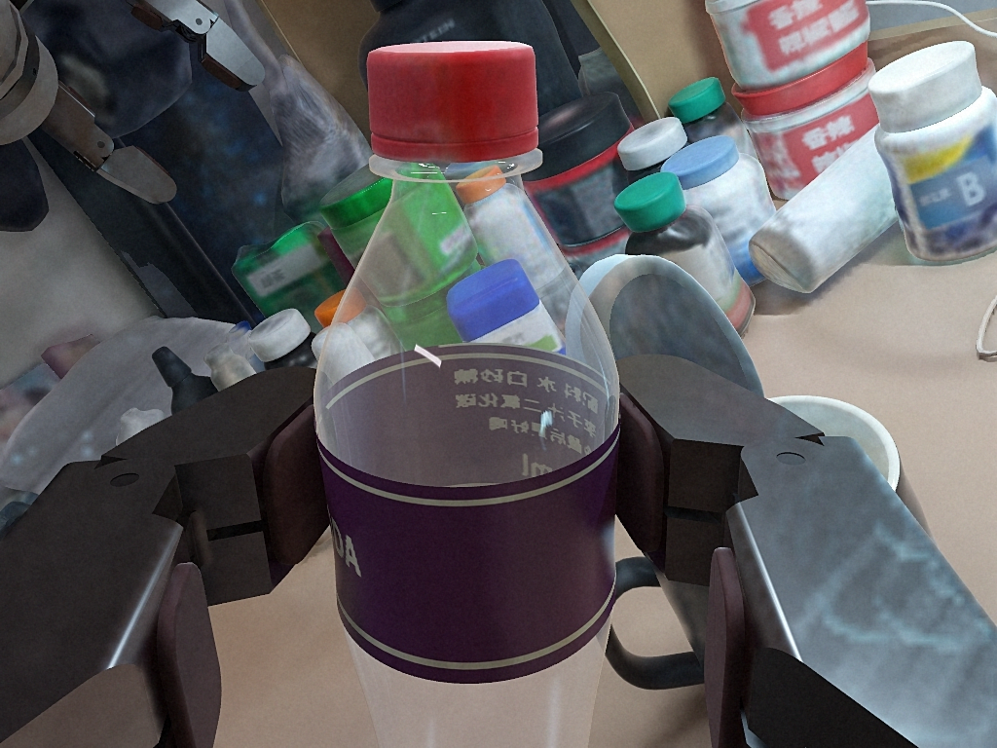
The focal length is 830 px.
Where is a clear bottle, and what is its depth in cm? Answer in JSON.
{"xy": [410, 369], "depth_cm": 15.0}
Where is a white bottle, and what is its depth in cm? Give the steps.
Pixel: (827, 234)
Edge pixels: (808, 184), (863, 248)
Apparent span = sqrt((863 - 808)^2 + (248 - 184)^2) = 84 px
True span ≈ 5.4 cm
Depth = focal length * true span / apparent span = 830 * 5.4 / 84 = 53.4 cm
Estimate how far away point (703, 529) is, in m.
0.166
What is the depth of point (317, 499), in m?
0.187
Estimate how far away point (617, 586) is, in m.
0.293
